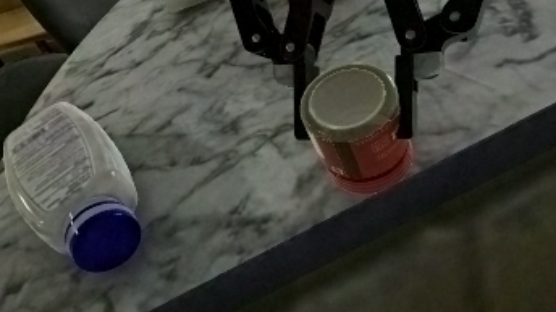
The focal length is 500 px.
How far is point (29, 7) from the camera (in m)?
0.733
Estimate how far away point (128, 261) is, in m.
0.285
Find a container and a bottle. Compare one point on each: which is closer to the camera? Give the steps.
Container: at (341, 97), depth ≈ 22.8 cm
Bottle: at (81, 160), depth ≈ 29.9 cm
Depths: 22.8 < 29.9
Closer to the camera: container
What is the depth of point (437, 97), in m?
0.293
